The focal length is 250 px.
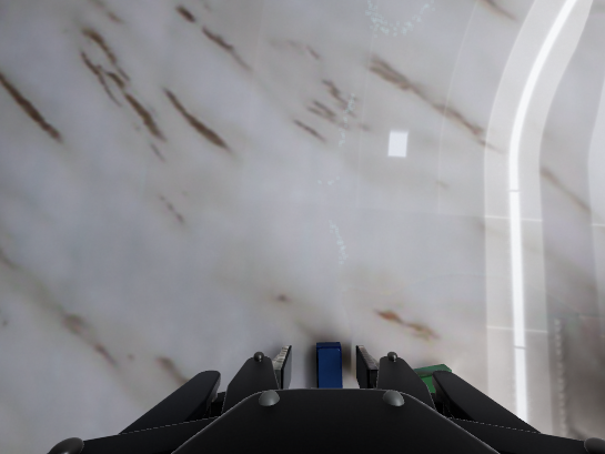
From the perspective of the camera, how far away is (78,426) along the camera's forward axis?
0.17m

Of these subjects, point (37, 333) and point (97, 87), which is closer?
point (37, 333)

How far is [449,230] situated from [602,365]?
129mm

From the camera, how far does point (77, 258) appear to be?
0.19 m

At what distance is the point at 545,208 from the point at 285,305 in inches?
7.73

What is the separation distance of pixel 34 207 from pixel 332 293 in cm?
22.2

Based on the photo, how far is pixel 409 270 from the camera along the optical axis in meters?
0.17

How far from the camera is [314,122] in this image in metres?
0.19

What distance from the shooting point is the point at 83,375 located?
0.17m

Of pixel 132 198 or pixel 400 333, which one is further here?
pixel 132 198

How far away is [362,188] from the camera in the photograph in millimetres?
181

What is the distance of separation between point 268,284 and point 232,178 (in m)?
0.08

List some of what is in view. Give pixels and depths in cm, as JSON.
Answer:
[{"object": "blue toy brick", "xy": [325, 363], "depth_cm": 15.2}]

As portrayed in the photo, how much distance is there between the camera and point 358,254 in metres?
0.17

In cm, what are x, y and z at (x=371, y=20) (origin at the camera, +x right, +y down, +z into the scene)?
(5.6, -15.9, 19.6)

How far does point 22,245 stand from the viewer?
19.3 centimetres

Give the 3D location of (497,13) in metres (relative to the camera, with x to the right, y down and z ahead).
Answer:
(0.152, -0.163, 0.187)

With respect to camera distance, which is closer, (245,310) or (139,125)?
(245,310)
